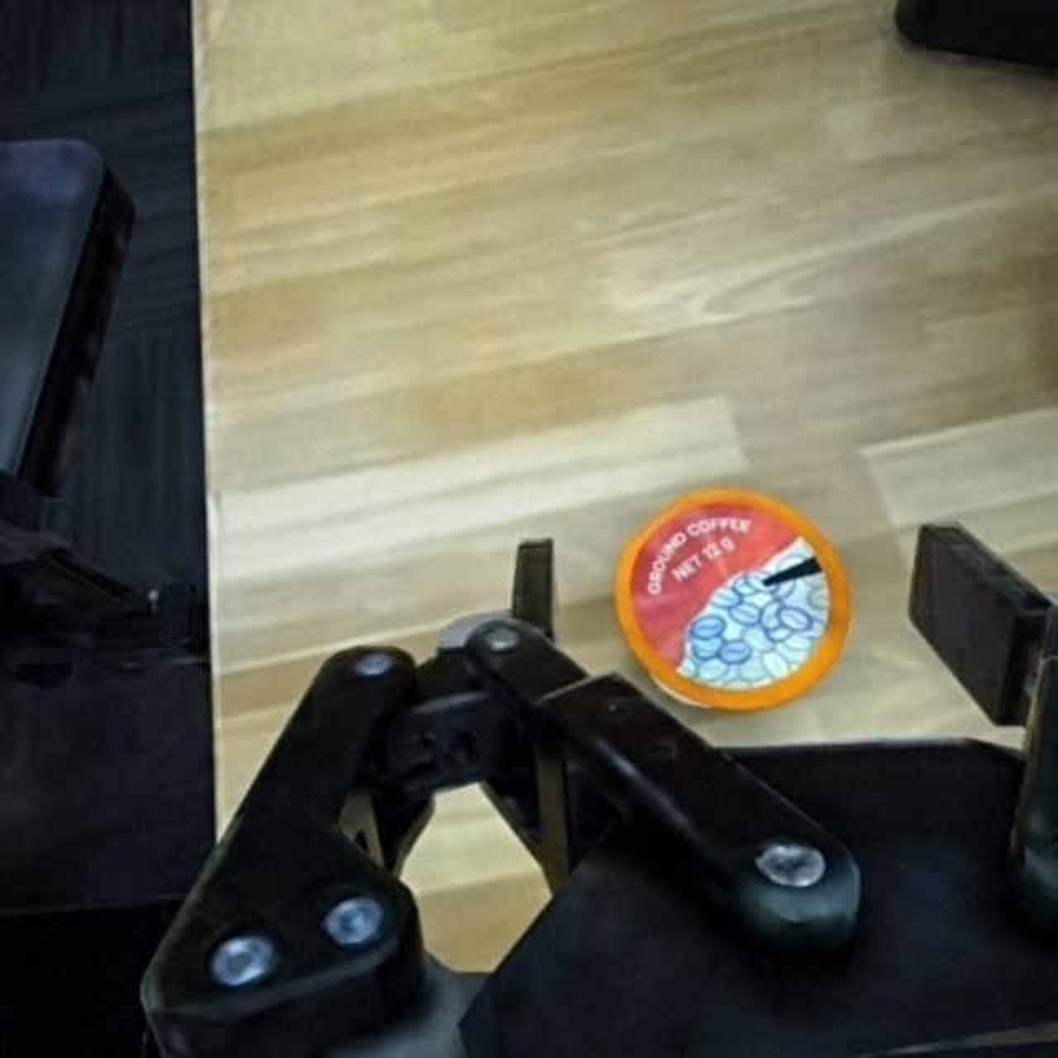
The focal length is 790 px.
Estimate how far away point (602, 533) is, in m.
0.23
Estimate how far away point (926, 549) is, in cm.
15.3
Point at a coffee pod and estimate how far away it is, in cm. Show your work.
Pixel: (733, 594)
Endpoints: (662, 512), (804, 690)
Size in pixels = √((804 − 662)² + (690 − 512)²) = 228 px
True size ≈ 5.0 cm
Depth = focal length × true size ÷ size in pixels = 790 × 5.0 ÷ 228 = 17.3 cm
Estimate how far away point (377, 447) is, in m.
0.25
